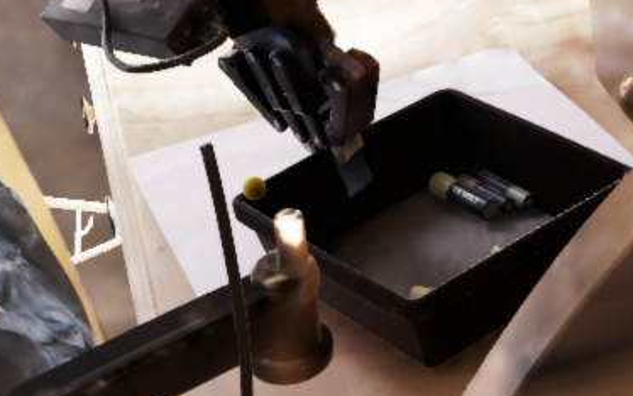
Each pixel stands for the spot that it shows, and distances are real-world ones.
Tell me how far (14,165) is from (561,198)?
0.49m

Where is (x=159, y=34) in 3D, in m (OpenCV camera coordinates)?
(-0.078, -0.081, 0.892)

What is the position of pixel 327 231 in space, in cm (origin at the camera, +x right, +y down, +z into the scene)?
(0.6, 1.9, 105.7)

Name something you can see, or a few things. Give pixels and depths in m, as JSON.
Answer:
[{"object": "white clothes hanger", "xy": [80, 207], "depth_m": 1.438}, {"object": "battery", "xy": [522, 202], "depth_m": 1.047}]

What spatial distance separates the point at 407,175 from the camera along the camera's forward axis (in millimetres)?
1083

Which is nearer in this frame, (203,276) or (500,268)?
(500,268)

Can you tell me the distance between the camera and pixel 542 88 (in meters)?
1.18

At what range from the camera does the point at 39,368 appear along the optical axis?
1.06m

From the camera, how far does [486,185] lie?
106.4 cm

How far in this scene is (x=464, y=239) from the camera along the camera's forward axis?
1036 mm

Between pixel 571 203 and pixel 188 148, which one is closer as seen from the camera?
pixel 571 203

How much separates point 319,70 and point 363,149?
0.270ft

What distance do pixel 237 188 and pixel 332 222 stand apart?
3.98 inches

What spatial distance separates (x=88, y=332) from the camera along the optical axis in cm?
115.8

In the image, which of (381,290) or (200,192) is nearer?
(381,290)

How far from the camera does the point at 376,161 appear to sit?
1068mm

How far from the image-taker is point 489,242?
1.03 metres

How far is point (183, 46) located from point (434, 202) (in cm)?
24.1
